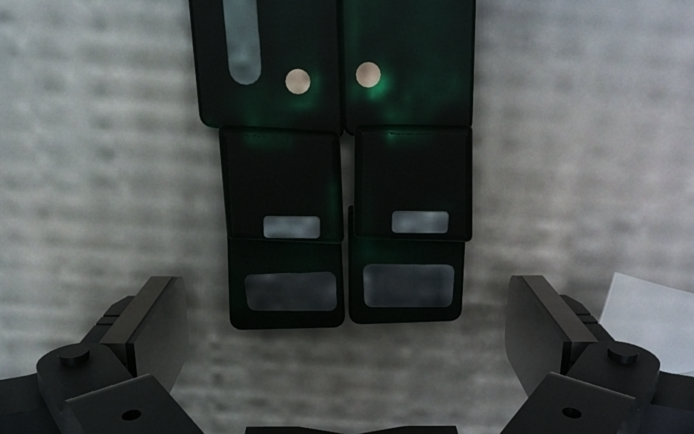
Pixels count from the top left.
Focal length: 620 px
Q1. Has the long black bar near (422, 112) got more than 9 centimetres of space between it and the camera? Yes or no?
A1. Yes.

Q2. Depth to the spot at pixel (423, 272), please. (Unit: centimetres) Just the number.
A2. 15.3

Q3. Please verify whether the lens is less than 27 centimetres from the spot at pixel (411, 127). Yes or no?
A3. Yes.

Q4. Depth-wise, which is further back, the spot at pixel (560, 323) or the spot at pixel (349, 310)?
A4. spot at pixel (349, 310)

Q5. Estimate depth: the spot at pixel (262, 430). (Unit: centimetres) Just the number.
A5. 9.1

